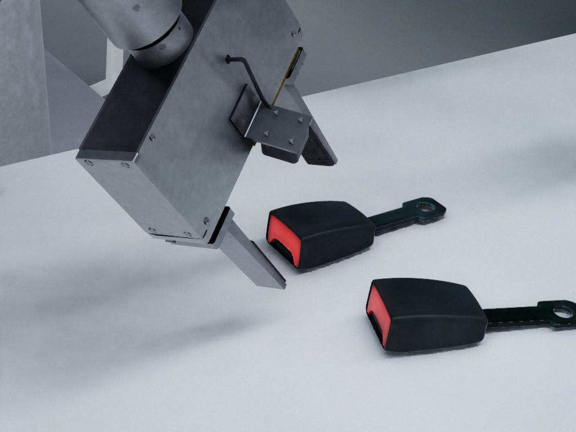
Q1. Let me know the depth of pixel (189, 249).
A: 0.794 m
B: 0.545 m
A1. A

Q2. what is distance of pixel (186, 59) to the camera
A: 1.037 m
B: 0.571 m
A2. B

Q3. Tell me how far into the scene pixel (572, 310) sits, measured from the camera.
A: 2.126 m
B: 1.254 m
C: 3.603 m
D: 0.740 m
A3. D

Q4. Pixel (162, 27) — depth?
A: 2.529 m
B: 0.555 m
C: 1.184 m
D: 5.400 m
A4. B

Q5. Check the photo: how much farther is pixel (29, 12) than pixel (544, 257)?
A: 0.024 m
B: 0.164 m
C: 0.086 m
D: 0.045 m
A5. B

Q6. What is the distance between the camera and pixel (363, 291)?
A: 0.358 m
B: 0.757 m
C: 1.600 m
D: 0.170 m
A6. B

